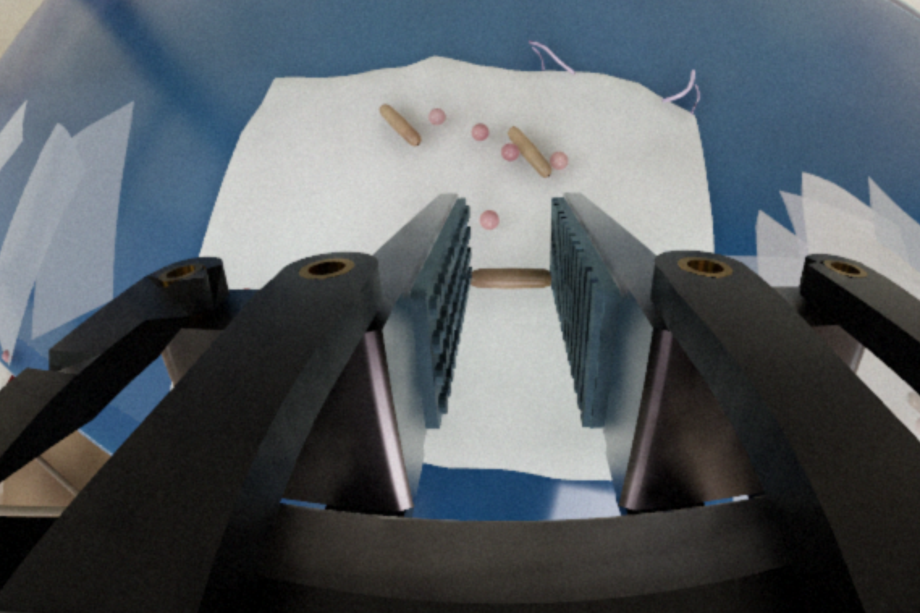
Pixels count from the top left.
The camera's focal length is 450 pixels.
If the gripper moves 7 cm in the direction it points, is it still short of the translucent bag at (57, 178), or not? (yes/no)
Answer:
No
Tell me how to nudge the arm so it's aiming right at the translucent bag at (57, 178). Answer in a sentence.
Answer:
Go 22.5 cm to the left and 2.8 cm up.
